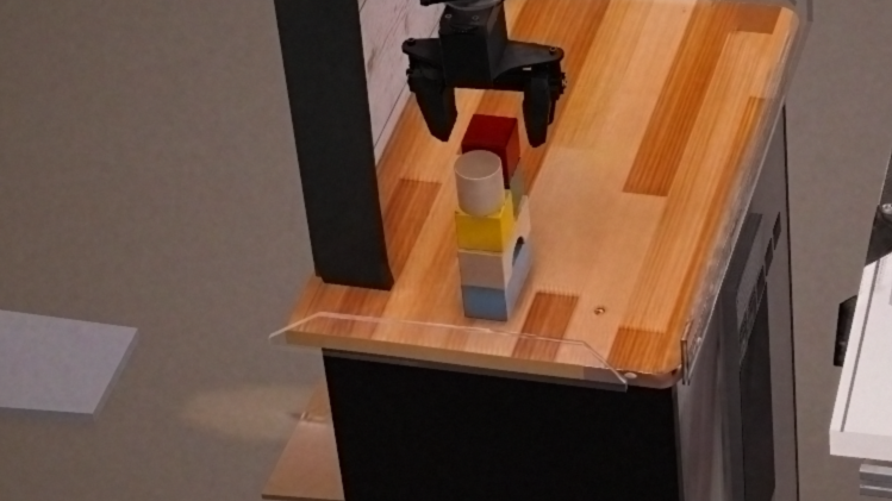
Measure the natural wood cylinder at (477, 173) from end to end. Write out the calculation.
Physical size: about 4.1 cm
Endpoints: (475, 150), (483, 216)
Size in the image = sqrt((483 - 475)^2 + (216 - 150)^2) = 66 px
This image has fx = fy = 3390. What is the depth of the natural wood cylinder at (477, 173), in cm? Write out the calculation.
Depth = focal length * physical size / size in the image = 3390 * 4.1 / 66 = 210.6 cm
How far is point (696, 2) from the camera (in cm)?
239.7
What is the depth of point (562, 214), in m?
2.219
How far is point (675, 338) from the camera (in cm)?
211.6
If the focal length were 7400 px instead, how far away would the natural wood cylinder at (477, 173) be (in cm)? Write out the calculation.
Depth = focal length * physical size / size in the image = 7400 * 4.1 / 66 = 459.7 cm
